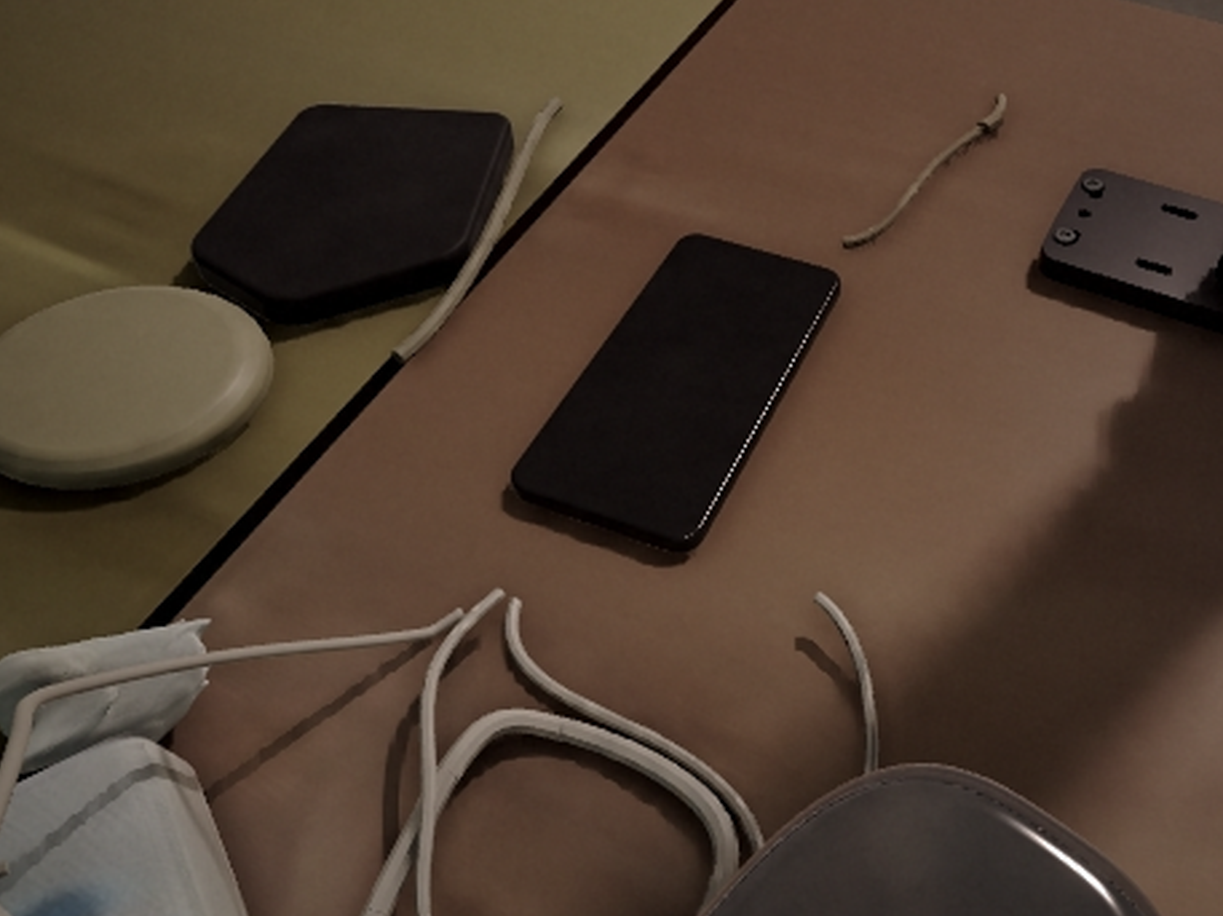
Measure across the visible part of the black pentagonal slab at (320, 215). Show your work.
Real span ≈ 11.3 cm
Opposite edges: (211, 215), (489, 215)
Span in the image = 489 - 211 = 278 px
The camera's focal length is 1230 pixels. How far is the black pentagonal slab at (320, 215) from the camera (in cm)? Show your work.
Distance from the camera = focal length × real span / span in the image = 1230 × 11.3 / 278 = 50.0 cm
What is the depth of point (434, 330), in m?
0.475
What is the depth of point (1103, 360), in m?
0.473
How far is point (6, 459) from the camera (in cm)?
41.8
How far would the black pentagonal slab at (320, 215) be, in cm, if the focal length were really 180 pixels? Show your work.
Distance from the camera = focal length × real span / span in the image = 180 × 11.3 / 278 = 7.3 cm
